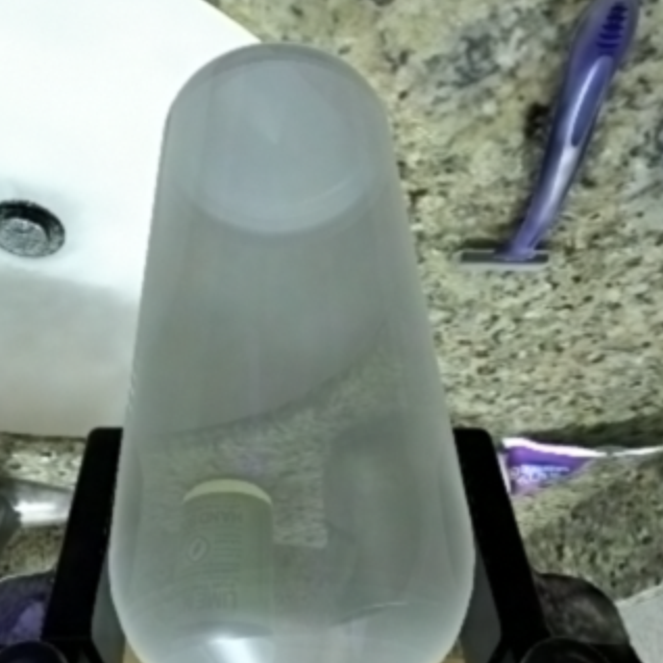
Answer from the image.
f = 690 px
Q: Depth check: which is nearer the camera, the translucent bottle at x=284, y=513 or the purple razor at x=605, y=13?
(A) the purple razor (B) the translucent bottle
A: (B) the translucent bottle
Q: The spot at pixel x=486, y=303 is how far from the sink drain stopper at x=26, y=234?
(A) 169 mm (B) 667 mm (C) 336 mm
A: (C) 336 mm
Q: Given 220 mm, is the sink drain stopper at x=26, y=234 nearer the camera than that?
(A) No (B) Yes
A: (A) No
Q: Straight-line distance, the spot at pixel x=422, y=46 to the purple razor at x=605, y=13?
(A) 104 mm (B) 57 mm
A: (B) 57 mm
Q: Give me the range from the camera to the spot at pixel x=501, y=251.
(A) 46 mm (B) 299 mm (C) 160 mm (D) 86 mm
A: (B) 299 mm
